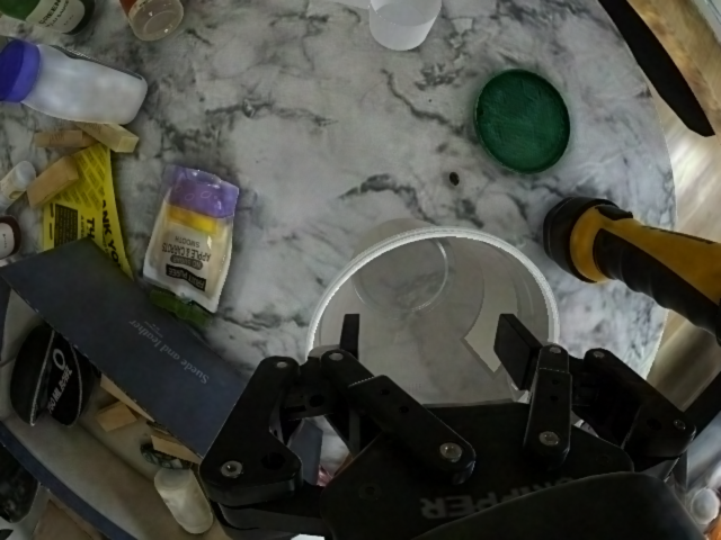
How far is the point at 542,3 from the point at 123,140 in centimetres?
37.1

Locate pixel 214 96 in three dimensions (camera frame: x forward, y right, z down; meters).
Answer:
(0.236, -0.116, -0.139)

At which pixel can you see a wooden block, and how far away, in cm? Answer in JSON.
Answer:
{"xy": [58, 180], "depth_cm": 23.3}

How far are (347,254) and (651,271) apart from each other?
0.701 ft

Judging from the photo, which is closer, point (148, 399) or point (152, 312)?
point (148, 399)

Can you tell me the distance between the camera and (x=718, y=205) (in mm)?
960

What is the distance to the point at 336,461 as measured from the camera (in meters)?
0.336

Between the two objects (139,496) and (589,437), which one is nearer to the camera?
(589,437)

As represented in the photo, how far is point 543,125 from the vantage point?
238 millimetres

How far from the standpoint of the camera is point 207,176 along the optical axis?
250 millimetres

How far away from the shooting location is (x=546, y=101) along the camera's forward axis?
23.2 centimetres

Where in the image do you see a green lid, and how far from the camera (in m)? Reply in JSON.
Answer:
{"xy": [533, 105], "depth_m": 0.234}

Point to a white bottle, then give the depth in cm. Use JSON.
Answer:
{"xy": [99, 82], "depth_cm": 16.2}

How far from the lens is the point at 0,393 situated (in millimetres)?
216

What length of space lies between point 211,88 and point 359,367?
0.247m

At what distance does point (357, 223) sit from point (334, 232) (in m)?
0.020

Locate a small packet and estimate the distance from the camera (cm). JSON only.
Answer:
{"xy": [196, 234], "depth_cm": 24.0}

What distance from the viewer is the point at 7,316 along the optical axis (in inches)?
7.37

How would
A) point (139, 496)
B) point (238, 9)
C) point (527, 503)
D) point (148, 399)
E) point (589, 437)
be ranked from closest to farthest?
point (527, 503) < point (589, 437) < point (148, 399) < point (238, 9) < point (139, 496)

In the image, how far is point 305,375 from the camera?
0.115 metres

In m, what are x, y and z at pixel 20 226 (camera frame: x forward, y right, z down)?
(0.263, -0.393, -0.050)
